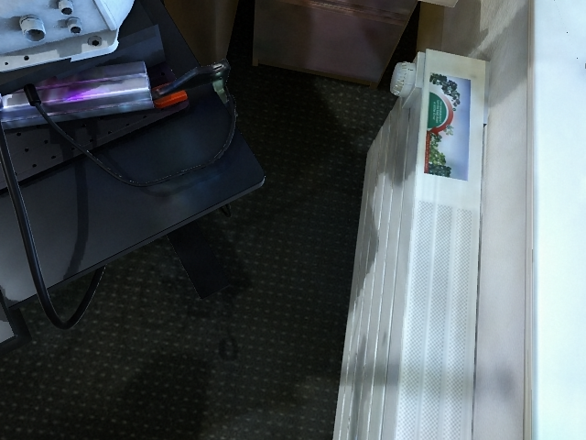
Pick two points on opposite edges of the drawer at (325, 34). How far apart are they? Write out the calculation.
Actual span ≈ 38.8 cm
Endpoints: (254, 21), (393, 48)
Apparent span = √((393 − 254)² + (48 − 21)²) = 142 px
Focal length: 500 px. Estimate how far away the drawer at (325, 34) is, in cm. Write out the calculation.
Distance from the camera = focal length × actual span / apparent span = 500 × 38.8 / 142 = 136.6 cm
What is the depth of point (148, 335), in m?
1.31
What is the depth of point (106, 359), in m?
1.28
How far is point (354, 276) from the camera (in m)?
1.22
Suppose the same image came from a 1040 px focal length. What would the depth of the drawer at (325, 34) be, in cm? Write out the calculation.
Distance from the camera = focal length × actual span / apparent span = 1040 × 38.8 / 142 = 284.2 cm
